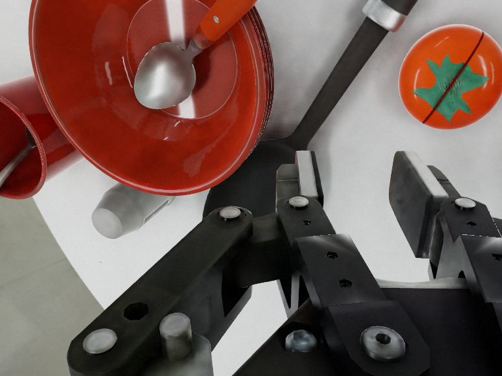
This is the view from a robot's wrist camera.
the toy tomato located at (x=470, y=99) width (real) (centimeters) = 3
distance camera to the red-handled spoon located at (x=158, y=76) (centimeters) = 33
